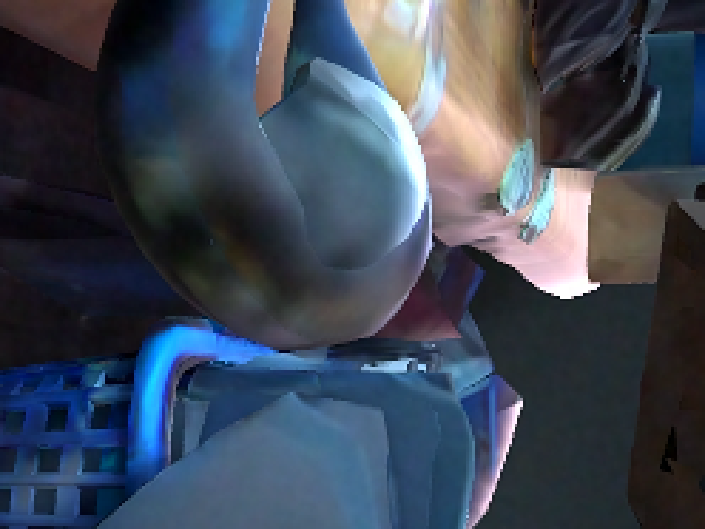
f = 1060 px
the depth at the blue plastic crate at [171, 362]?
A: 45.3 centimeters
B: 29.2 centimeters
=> A
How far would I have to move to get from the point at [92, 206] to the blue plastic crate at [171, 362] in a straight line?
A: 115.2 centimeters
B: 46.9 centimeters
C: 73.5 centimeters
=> C
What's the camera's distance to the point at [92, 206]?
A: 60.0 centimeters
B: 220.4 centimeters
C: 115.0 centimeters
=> C
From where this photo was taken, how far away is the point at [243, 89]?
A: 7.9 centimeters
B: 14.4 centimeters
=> A
